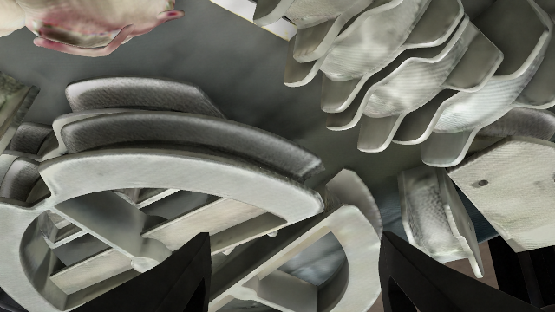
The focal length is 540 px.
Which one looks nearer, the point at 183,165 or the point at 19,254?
the point at 183,165

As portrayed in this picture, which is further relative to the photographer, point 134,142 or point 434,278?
point 134,142

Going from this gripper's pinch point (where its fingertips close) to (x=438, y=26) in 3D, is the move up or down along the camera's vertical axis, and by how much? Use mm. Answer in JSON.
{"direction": "up", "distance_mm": 86}

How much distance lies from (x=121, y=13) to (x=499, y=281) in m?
0.622

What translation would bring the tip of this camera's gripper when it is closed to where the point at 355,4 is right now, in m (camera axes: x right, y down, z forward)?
(0.030, -0.097, 0.079)

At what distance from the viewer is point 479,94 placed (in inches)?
10.60

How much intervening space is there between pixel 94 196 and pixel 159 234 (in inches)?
1.95

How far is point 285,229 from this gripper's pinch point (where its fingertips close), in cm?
24.7

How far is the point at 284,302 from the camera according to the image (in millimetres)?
468

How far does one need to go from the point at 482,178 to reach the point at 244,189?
14.8 centimetres

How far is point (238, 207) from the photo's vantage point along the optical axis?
33.7 centimetres

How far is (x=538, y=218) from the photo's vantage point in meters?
0.356

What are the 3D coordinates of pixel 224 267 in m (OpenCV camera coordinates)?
(-0.047, 0.099, 0.476)

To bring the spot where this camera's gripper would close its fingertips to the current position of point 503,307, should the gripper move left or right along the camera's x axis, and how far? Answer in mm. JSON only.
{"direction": "right", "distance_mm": 37}

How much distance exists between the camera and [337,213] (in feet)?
1.193

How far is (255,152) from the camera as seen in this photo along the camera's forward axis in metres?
0.320

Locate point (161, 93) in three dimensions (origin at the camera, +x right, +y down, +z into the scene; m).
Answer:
(-0.072, -0.039, 0.334)

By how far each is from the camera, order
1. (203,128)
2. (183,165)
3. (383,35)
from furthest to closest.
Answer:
(203,128) > (183,165) > (383,35)

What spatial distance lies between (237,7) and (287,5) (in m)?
0.057

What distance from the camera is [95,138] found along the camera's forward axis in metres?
0.320

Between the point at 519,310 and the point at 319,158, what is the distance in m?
0.227

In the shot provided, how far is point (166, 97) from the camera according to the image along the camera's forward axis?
0.336m

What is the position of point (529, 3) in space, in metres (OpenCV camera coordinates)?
(0.120, -0.073, 0.257)

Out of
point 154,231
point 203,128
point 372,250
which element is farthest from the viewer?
point 372,250

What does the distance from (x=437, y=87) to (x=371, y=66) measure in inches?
1.42

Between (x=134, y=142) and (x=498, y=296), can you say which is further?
(x=134, y=142)

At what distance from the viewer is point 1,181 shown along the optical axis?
366mm
